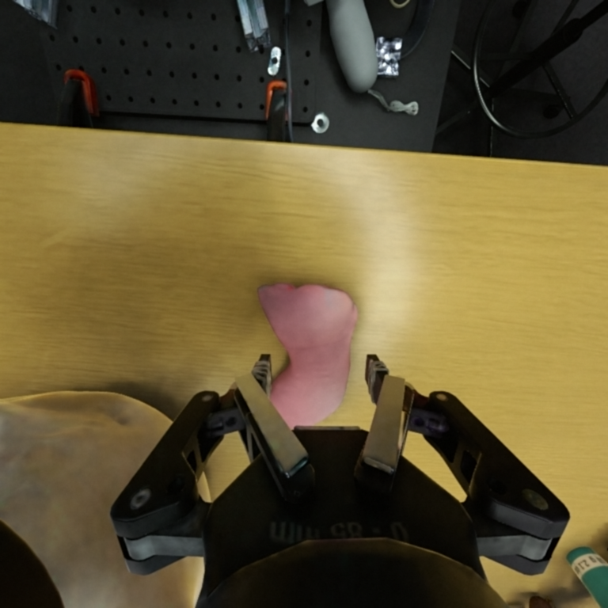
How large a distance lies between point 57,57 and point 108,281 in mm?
284

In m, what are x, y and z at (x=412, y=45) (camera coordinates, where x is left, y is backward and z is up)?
(-0.122, -0.257, 0.290)

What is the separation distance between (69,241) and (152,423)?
163mm

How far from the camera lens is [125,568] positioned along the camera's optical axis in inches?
4.11

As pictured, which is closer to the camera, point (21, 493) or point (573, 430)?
point (21, 493)

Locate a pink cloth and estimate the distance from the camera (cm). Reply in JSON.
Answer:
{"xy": [322, 332], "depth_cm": 18.4}

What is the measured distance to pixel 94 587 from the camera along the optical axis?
91 mm

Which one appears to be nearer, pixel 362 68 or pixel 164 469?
pixel 164 469

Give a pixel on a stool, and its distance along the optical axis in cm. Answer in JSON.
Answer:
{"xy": [574, 25], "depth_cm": 61.8}

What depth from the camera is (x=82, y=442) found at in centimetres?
13.0

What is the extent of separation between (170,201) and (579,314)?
0.372 m

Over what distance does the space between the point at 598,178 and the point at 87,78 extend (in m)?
0.501

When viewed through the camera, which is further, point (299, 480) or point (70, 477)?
point (70, 477)

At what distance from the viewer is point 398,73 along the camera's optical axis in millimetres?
267

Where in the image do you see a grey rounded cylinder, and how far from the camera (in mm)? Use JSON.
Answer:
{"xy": [355, 36], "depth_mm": 227}

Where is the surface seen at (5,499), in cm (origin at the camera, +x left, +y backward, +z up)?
(12.3, -9.4, -8.0)

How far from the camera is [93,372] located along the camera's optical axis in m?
0.221

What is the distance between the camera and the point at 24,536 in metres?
0.089

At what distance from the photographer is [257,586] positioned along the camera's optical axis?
4.1 centimetres

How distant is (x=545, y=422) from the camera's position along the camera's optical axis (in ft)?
0.810
